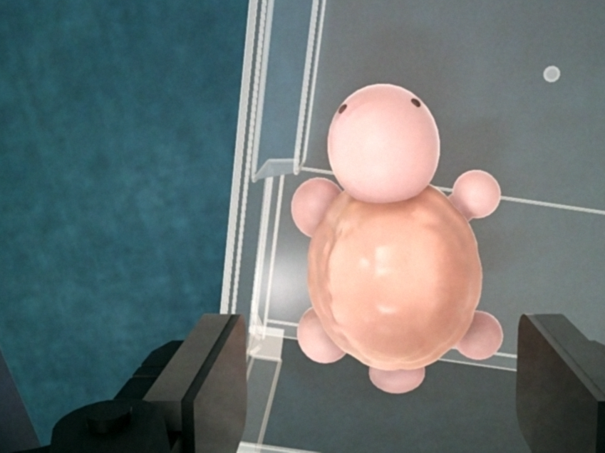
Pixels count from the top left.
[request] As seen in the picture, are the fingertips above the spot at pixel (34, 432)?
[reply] yes
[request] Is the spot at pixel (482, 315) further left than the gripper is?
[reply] no
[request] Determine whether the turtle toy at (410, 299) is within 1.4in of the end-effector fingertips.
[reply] no
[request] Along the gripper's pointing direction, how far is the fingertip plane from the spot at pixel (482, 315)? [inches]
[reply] ~2.7in
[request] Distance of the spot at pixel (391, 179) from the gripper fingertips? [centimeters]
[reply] ~5.9cm
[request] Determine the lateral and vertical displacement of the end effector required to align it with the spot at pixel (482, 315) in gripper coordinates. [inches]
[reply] right 1.2in / down 0.5in
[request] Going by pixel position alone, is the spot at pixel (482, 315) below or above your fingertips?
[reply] above
